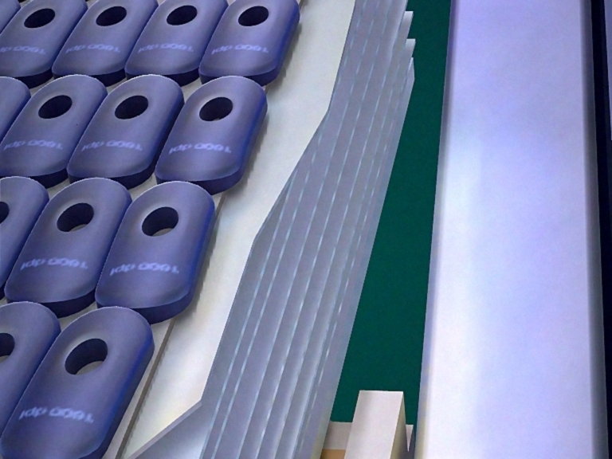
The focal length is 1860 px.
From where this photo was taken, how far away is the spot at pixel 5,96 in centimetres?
52.9 centimeters

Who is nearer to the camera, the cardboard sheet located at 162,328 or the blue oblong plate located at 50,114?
the cardboard sheet

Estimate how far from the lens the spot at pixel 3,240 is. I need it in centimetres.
46.3 centimeters

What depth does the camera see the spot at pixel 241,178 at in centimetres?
48.6 centimeters

